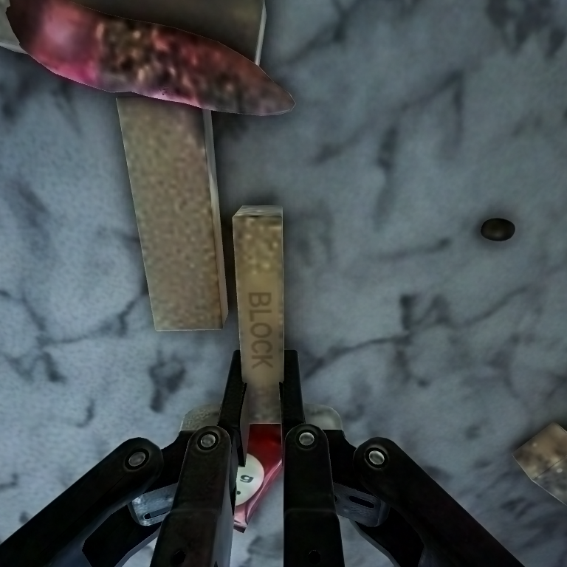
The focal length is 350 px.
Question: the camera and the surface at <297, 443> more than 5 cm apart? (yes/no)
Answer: yes

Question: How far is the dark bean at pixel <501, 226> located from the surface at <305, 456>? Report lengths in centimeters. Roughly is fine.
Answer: 10

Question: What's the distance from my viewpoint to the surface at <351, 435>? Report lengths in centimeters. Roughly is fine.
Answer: 16

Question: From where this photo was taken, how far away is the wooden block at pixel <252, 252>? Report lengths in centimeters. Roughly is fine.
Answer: 10

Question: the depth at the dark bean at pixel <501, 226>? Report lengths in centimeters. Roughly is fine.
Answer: 12

